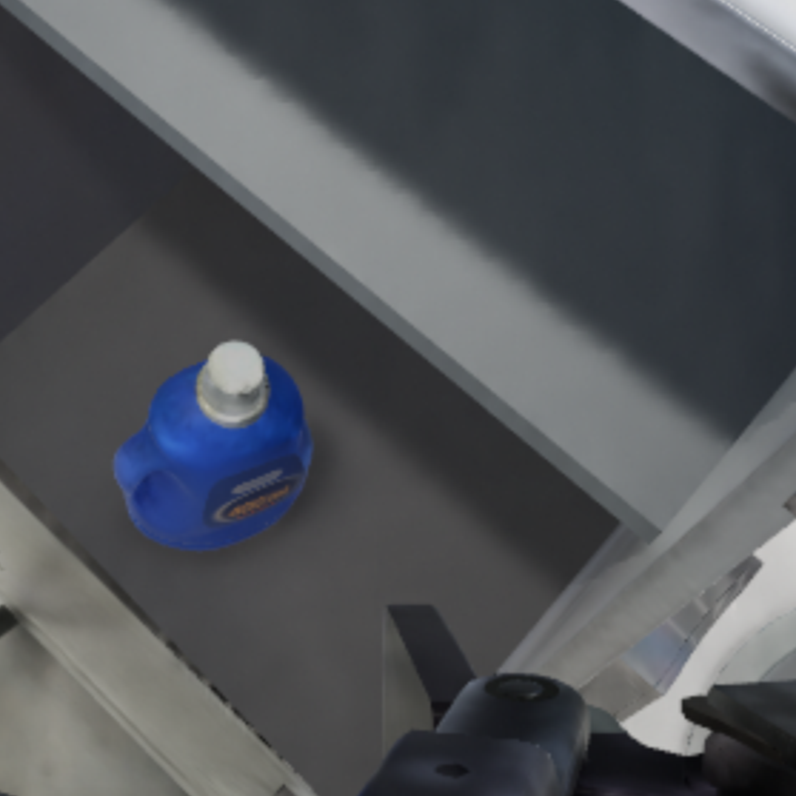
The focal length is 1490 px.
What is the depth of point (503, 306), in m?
0.316
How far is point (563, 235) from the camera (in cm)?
32.5
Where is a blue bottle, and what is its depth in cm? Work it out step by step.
Pixel: (238, 469)
Edge pixels: (123, 489), (304, 419)
Size in the image = sqrt((304 - 123)**2 + (489 - 419)**2) = 194 px
Real size ~ 7.1 cm
Distance from the camera = focal length * real size / size in the image = 1490 * 7.1 / 194 = 54.5 cm
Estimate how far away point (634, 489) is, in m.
0.298
